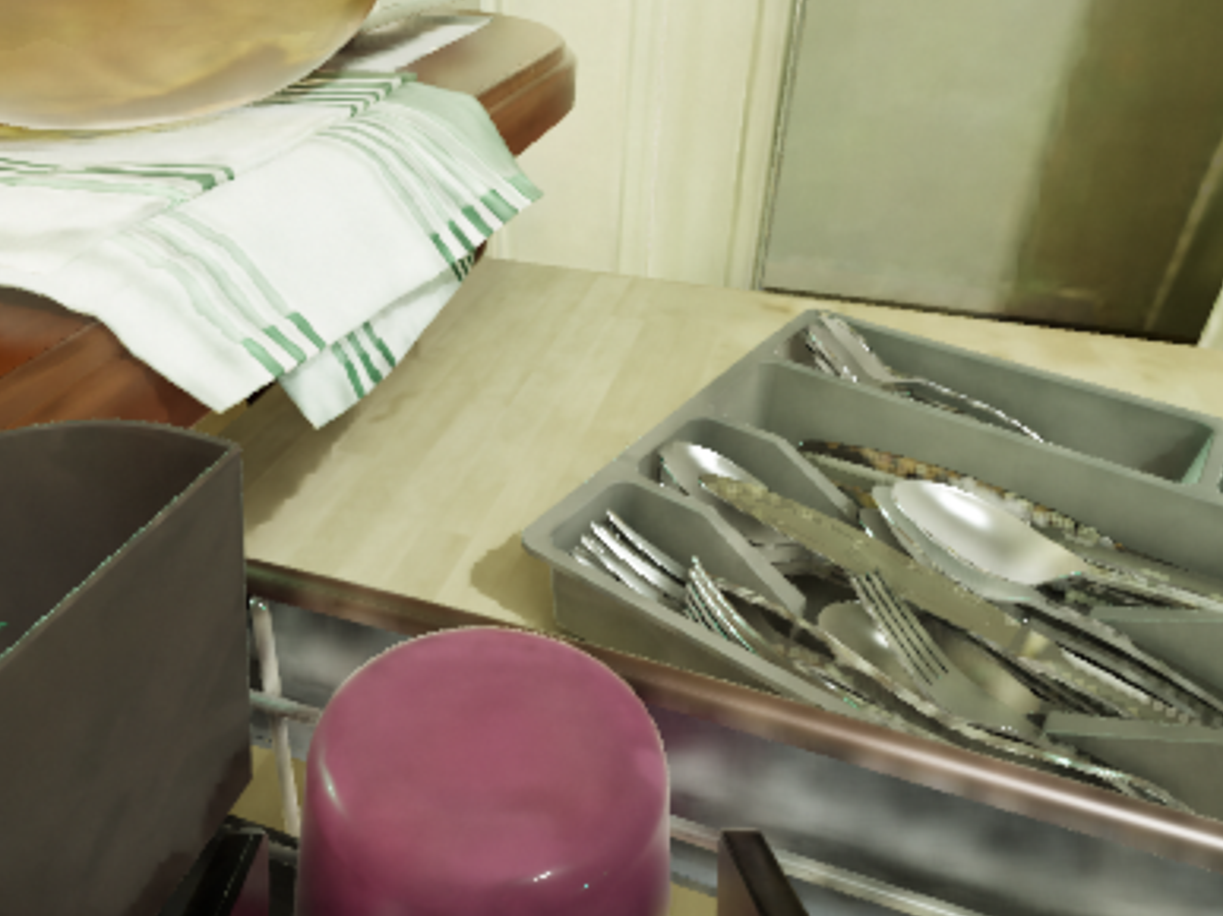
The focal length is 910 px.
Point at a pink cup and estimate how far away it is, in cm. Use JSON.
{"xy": [462, 832], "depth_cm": 12.7}
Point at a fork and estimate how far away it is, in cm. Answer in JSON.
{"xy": [952, 699], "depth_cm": 30.0}
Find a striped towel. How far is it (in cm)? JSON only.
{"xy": [254, 295], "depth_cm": 27.0}
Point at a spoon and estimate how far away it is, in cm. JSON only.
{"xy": [984, 532], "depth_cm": 36.2}
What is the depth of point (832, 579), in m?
0.359
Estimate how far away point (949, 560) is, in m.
0.361
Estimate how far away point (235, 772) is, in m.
0.219
